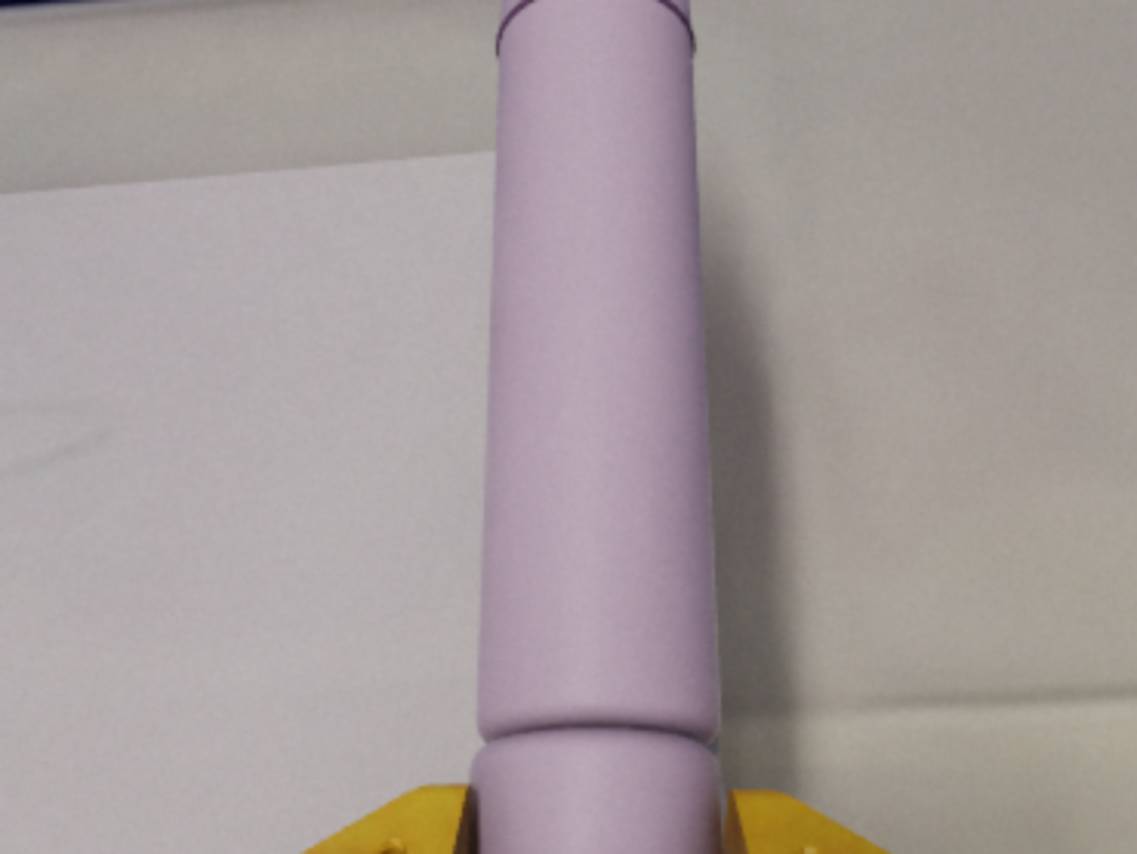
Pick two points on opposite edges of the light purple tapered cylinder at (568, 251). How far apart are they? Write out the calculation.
Physical size ~ 2.1 cm
Endpoints: (493, 250), (702, 253)
Apparent size = sqrt((702 - 493)**2 + (253 - 250)**2) = 209 px
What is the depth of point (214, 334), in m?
0.272
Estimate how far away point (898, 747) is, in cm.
22.7
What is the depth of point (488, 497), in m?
0.124
